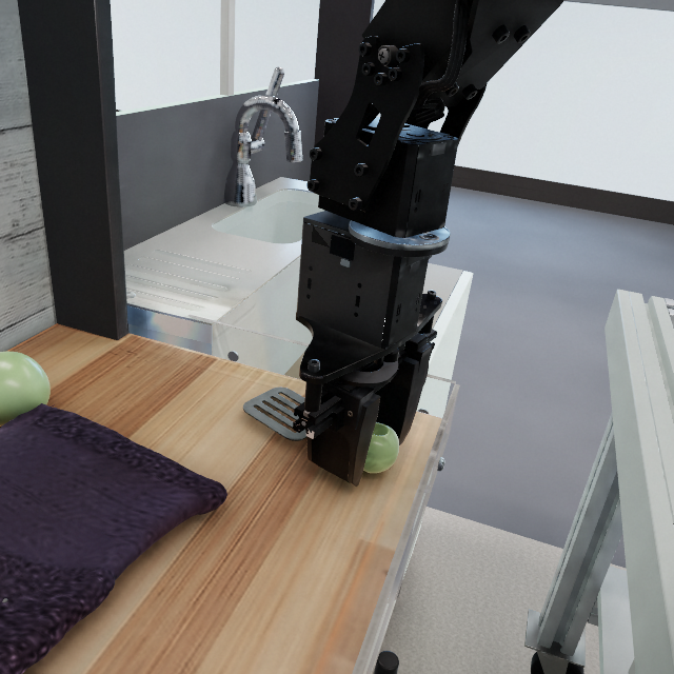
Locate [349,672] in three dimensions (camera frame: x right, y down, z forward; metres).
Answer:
(0.004, 0.108, 0.204)

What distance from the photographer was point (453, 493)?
1.066 m

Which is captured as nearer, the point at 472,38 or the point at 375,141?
the point at 472,38

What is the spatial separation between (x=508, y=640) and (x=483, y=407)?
55.8 cm

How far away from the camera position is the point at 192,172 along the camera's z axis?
51.6 centimetres

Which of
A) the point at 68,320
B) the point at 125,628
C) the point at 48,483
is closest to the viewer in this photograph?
the point at 125,628

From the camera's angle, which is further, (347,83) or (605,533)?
(347,83)

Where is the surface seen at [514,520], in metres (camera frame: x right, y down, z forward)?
(0.286, 0.296, 1.021)

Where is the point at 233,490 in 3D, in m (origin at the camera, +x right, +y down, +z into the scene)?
(-0.045, 0.066, 0.275)

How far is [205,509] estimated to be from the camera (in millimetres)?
250

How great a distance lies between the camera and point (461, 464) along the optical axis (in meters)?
1.136

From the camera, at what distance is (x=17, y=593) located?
20.4cm

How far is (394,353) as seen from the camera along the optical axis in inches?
10.22

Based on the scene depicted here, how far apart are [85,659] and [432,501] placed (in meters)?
0.891

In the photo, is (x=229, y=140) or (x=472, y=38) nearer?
(x=472, y=38)

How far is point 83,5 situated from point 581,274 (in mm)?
2015

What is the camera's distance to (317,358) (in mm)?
239

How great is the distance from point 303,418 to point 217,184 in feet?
1.223

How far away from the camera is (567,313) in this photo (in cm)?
179.0

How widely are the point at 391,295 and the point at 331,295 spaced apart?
28 mm

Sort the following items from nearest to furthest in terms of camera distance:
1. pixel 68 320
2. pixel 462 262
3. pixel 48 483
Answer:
pixel 48 483, pixel 68 320, pixel 462 262

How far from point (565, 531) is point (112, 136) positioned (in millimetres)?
929

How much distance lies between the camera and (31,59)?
0.322 metres
